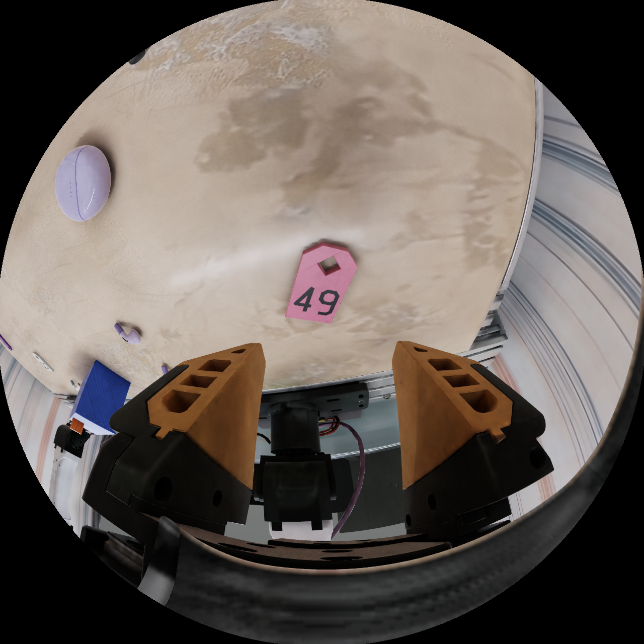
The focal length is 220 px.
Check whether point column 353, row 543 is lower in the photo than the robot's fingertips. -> yes
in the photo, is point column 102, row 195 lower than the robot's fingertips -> no
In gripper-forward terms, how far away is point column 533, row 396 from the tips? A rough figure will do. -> 1 in
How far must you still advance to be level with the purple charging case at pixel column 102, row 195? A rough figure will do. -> 1 in
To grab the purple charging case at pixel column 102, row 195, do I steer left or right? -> left
